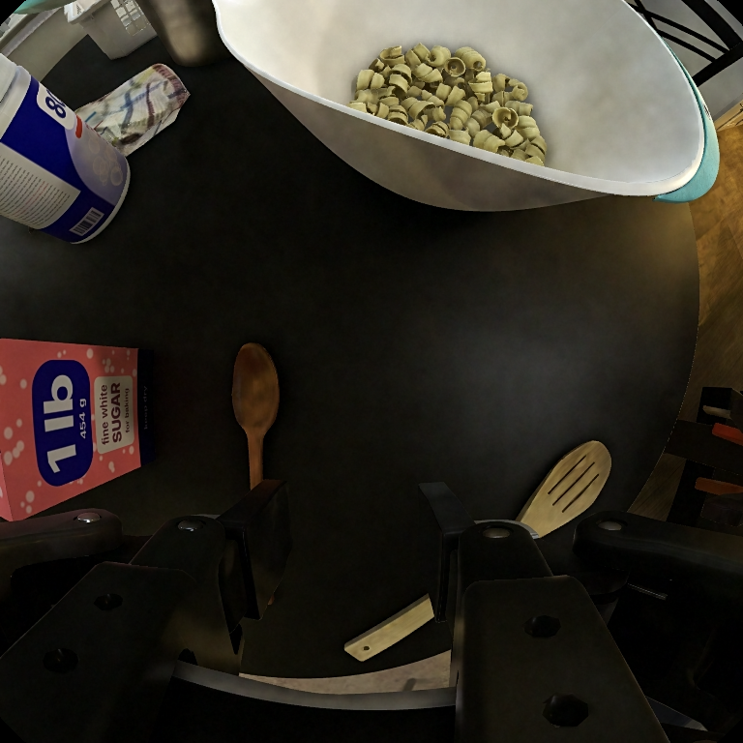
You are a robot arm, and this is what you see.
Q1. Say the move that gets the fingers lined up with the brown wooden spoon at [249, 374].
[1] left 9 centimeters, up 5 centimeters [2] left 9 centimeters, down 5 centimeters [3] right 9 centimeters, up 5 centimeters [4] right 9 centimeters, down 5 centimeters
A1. [1] left 9 centimeters, up 5 centimeters

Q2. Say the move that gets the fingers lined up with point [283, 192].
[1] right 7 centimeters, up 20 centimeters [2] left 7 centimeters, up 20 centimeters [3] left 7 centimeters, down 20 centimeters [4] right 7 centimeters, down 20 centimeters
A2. [2] left 7 centimeters, up 20 centimeters

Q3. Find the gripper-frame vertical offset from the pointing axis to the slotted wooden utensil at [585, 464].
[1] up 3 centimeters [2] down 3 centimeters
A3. [2] down 3 centimeters

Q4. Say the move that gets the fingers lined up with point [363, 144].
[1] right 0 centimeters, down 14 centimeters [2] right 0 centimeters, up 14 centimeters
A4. [2] right 0 centimeters, up 14 centimeters

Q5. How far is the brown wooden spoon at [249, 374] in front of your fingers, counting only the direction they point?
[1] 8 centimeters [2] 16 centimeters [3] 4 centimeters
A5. [2] 16 centimeters

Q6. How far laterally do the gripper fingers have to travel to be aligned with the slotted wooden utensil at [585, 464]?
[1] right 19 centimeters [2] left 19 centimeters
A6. [1] right 19 centimeters

